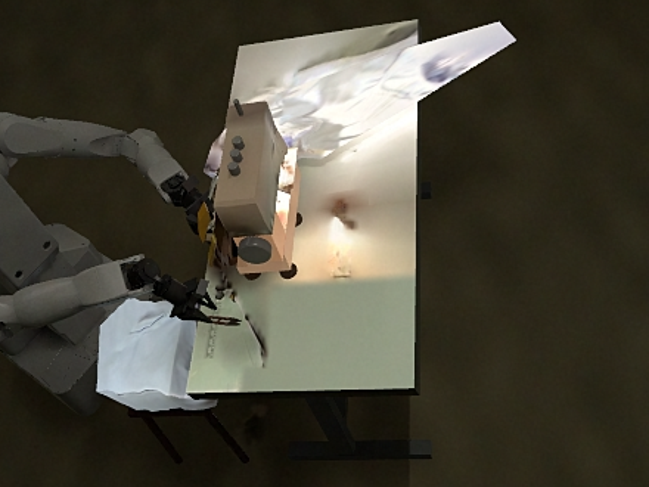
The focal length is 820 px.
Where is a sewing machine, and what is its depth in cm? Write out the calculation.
Position in the image: (258, 228)
Edges: (244, 275), (260, 102)
Span in pixels = √((260 − 244)² + (275 − 102)²) = 174 px
True span ≈ 44.6 cm
Distance from the camera = focal length × true span / span in pixels = 820 × 44.6 / 174 = 210.2 cm
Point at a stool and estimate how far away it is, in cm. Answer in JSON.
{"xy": [151, 422], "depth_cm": 253.6}
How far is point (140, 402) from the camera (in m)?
2.344
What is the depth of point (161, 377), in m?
2.270
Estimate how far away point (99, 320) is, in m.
2.872
